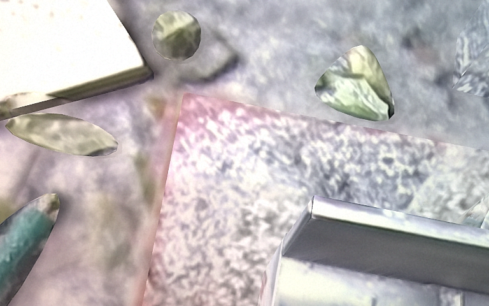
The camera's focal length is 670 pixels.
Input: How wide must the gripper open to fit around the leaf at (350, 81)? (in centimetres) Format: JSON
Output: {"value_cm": 6.1}
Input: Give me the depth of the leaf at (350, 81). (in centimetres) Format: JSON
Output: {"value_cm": 51.2}
